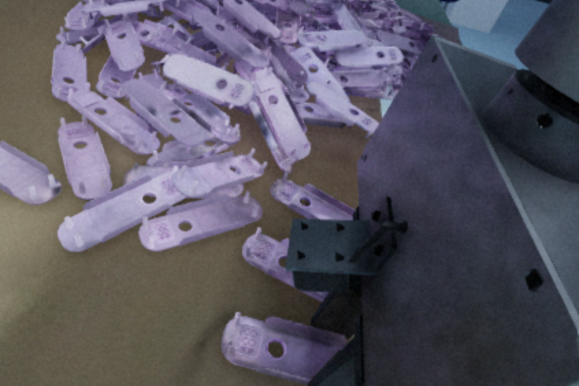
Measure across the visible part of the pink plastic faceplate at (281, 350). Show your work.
True span: about 3.2 cm
Edges: (275, 376), (289, 320)
Span in the image = sqrt((289 - 275)^2 + (376 - 320)^2) = 58 px
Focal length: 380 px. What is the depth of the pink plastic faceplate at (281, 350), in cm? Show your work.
Depth = focal length * true span / span in the image = 380 * 3.2 / 58 = 21.0 cm
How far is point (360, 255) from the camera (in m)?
0.16
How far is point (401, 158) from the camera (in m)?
0.16
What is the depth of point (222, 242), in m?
0.28
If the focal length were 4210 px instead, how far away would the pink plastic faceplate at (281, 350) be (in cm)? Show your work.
Depth = focal length * true span / span in the image = 4210 * 3.2 / 58 = 232.3 cm
